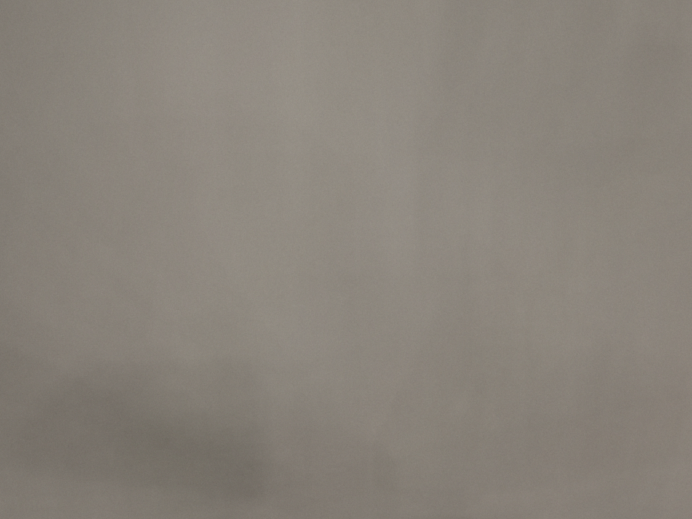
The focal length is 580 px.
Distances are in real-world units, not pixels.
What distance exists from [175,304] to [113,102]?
0.108 ft

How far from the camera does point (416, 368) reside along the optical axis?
9.8cm

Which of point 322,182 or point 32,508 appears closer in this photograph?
point 322,182

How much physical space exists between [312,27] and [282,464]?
0.248ft

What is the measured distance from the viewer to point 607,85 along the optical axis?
7.8 centimetres

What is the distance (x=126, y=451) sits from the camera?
0.352ft

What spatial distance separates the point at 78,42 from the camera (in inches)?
3.11

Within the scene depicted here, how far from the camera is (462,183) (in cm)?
8.5

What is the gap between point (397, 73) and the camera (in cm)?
7.9

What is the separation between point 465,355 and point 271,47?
5.7cm

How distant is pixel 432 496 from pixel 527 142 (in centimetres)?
6.7

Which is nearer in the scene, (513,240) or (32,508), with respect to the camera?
(513,240)

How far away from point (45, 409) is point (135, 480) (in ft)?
0.071

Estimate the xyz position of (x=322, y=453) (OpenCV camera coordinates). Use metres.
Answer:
(-0.004, 0.035, 0.106)

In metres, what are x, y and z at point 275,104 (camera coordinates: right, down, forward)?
(-0.010, -0.022, 0.081)

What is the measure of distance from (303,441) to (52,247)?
0.054m

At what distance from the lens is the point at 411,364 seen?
97 millimetres

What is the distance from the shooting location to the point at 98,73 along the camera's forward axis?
81 millimetres

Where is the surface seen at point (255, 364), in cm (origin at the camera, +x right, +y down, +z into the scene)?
(-1.6, 1.8, 9.9)

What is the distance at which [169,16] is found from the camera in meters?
0.077

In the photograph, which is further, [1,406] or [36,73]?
[1,406]
